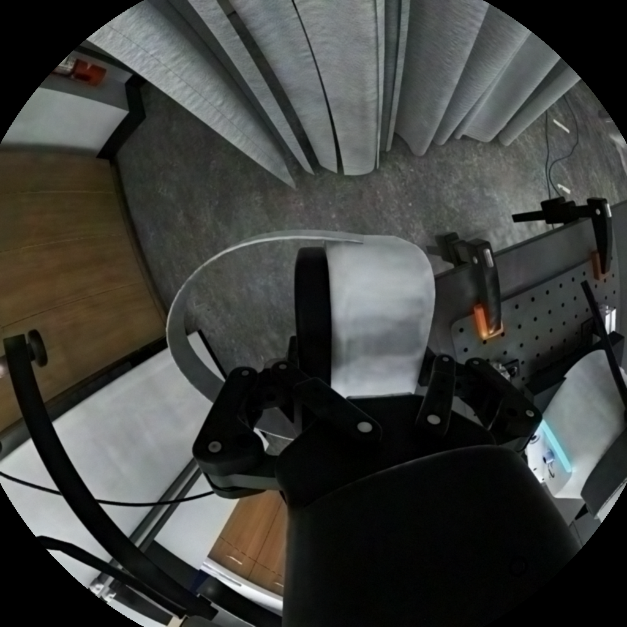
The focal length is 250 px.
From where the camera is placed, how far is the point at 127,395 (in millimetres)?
693

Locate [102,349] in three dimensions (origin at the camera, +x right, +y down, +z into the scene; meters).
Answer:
(-0.982, 0.170, 0.839)

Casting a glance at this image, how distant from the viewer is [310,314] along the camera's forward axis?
0.396ft

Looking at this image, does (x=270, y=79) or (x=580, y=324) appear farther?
(x=270, y=79)

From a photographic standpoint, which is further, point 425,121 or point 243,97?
point 425,121

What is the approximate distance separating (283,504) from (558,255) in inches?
74.10

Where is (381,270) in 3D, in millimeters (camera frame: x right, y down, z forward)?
(33, -21, 114)

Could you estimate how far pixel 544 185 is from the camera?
668 millimetres

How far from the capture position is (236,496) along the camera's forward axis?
71mm

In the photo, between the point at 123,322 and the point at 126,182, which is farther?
the point at 126,182

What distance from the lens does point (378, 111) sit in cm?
40.9

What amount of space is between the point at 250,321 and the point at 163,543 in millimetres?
1088

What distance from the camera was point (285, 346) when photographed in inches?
46.64

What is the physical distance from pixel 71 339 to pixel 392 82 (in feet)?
4.75

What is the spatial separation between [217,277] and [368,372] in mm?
1180

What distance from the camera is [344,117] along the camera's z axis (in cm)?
48.2

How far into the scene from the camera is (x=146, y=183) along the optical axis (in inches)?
44.14
